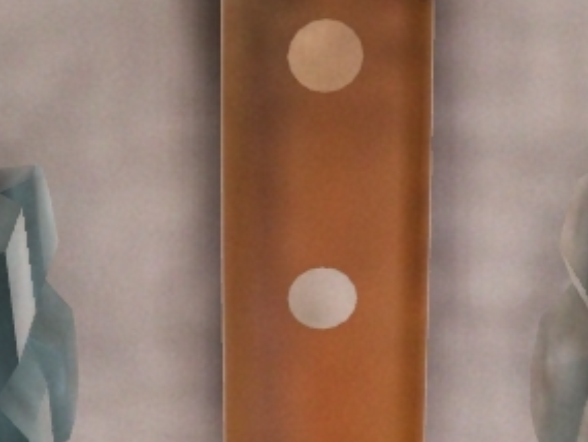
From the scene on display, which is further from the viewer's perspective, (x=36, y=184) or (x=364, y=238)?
(x=364, y=238)

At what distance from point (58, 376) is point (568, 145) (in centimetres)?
5.1

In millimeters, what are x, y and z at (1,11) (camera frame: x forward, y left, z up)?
(104, 25, 18)

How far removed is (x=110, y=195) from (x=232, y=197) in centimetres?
1.5

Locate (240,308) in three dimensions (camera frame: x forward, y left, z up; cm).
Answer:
(10.5, 0.5, -0.7)

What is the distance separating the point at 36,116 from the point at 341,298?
3.1 cm

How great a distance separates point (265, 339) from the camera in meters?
0.106

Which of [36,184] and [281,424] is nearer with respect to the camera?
[36,184]

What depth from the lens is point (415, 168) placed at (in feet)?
0.329

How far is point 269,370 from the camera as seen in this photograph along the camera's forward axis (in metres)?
0.107

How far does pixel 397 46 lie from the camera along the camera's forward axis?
0.314 feet

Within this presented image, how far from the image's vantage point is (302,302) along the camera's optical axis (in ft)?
0.342

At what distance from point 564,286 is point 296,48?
3.7 centimetres

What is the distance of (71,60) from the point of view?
0.106m

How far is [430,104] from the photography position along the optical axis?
0.326 feet

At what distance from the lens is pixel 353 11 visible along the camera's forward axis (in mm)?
95

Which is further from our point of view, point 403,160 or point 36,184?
point 403,160

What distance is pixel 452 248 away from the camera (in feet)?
0.373

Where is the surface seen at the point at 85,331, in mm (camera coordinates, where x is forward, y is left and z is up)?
(116, 20, -10)

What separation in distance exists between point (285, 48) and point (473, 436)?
47 mm
